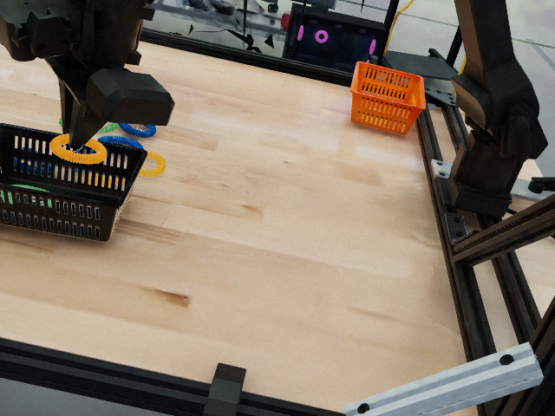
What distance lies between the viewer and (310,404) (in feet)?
1.516

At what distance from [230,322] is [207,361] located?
4.9 centimetres

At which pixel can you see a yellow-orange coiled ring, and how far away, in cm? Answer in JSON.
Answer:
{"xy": [158, 171], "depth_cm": 69.3}

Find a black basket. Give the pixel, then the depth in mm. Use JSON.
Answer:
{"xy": [69, 217], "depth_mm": 551}

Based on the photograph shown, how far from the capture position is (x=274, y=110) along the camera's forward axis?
92.5 cm

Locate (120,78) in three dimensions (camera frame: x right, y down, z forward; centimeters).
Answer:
(-12.3, -10.1, 47.6)

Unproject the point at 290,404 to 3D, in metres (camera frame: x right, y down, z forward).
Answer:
(0.010, 0.147, 0.457)

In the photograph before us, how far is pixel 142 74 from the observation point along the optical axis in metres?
0.502

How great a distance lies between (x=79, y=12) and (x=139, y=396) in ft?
0.982

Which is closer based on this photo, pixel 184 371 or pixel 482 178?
pixel 184 371

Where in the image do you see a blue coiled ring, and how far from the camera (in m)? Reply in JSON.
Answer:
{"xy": [149, 130], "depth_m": 0.772}

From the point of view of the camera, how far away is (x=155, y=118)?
491 mm

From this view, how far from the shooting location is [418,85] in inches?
39.46

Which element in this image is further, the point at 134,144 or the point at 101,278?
the point at 134,144

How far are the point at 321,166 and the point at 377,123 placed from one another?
0.567 ft

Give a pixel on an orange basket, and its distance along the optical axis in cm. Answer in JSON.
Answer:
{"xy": [395, 113], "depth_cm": 90.5}

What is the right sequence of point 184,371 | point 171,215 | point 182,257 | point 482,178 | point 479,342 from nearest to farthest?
point 184,371 < point 479,342 < point 182,257 < point 171,215 < point 482,178

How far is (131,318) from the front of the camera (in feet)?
1.648

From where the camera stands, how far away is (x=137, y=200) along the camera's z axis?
0.650m

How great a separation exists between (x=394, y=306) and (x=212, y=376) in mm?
200

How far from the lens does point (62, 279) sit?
0.526 meters
